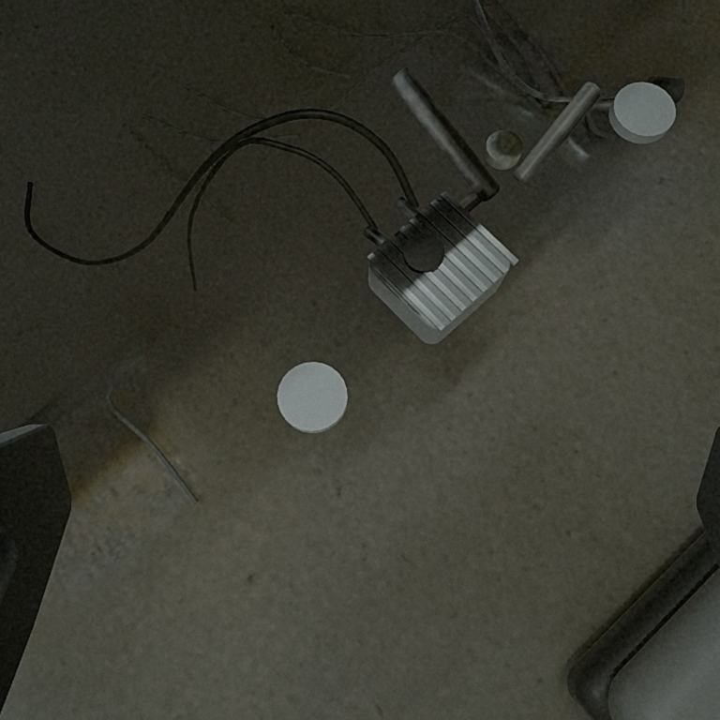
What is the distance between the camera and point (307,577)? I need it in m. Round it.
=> Around 0.79 m.
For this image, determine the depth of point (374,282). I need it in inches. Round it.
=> It's 21 in away.
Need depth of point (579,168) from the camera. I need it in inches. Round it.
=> Its depth is about 37 in.
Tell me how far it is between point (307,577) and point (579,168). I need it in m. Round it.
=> Roughly 0.68 m.
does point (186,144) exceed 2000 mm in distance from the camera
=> no
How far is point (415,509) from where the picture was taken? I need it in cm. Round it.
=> 81 cm, roughly.
